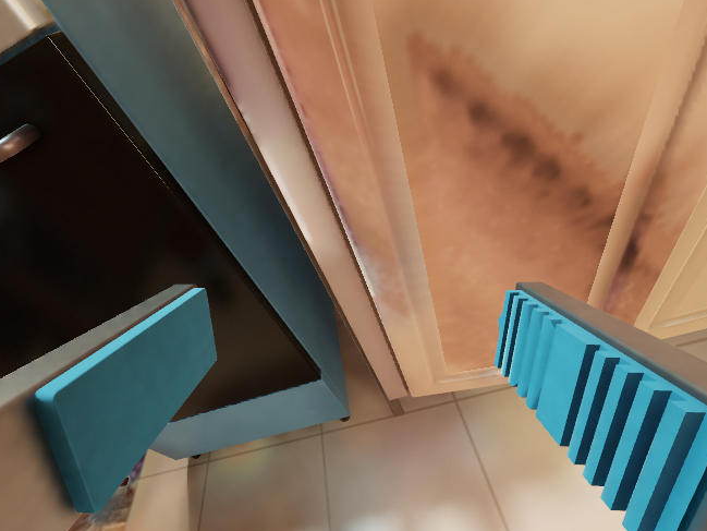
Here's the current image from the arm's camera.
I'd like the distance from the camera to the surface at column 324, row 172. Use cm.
Roughly 33.0 centimeters
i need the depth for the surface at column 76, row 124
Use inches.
Roughly 11.5 inches
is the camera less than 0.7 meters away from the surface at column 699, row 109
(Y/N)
Y
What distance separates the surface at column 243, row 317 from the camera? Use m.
Roughly 0.485 meters
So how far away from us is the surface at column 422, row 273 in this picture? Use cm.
Roughly 43.0 centimeters
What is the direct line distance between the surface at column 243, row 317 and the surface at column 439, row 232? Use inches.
Roughly 12.3 inches
